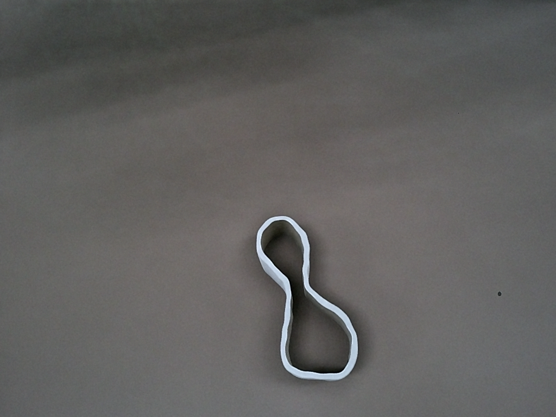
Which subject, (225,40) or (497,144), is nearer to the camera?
(497,144)

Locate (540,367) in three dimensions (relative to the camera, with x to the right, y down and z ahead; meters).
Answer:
(0.096, 0.058, 0.116)

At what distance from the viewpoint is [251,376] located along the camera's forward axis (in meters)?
0.13

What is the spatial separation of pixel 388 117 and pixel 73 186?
0.615 feet

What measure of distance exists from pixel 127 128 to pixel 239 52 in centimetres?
9.6

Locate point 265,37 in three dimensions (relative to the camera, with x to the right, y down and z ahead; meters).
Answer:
(-0.009, -0.127, 0.237)

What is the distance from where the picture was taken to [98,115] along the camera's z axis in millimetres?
215

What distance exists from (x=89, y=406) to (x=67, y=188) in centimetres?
11.8

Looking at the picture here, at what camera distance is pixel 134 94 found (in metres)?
0.22

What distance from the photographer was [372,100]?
19.3cm

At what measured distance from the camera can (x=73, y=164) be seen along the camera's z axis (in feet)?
0.64

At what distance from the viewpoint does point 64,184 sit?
0.19 meters

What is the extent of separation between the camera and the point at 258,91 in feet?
0.68

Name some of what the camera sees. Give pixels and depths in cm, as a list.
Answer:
- white figure eight band (272,227): 14.5 cm

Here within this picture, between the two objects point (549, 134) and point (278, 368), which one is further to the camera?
point (549, 134)

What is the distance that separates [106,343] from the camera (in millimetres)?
139

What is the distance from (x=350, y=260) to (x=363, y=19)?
0.612ft

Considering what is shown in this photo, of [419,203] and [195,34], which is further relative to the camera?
[195,34]
